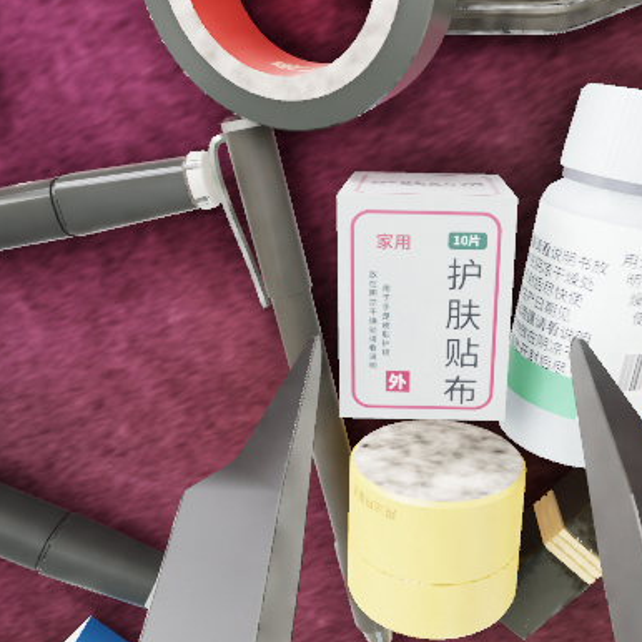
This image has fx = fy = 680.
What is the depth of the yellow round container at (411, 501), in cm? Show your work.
Actual size ≈ 3.8 cm
Edge pixels: (349, 501), (523, 501)
Size in the image = 523 − 349 = 174 px
Distance = focal length × actual size / size in the image = 680 × 3.8 / 174 = 14.9 cm
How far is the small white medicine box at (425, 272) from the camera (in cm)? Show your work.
Actual size ≈ 5.2 cm
Edge pixels: (423, 419), (428, 173)
Size in the image = √((428 − 423)² + (419 − 173)²) = 246 px
Distance = focal length × actual size / size in the image = 680 × 5.2 / 246 = 14.4 cm
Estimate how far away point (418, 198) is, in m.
0.126
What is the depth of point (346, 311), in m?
0.132
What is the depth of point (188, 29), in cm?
13.4
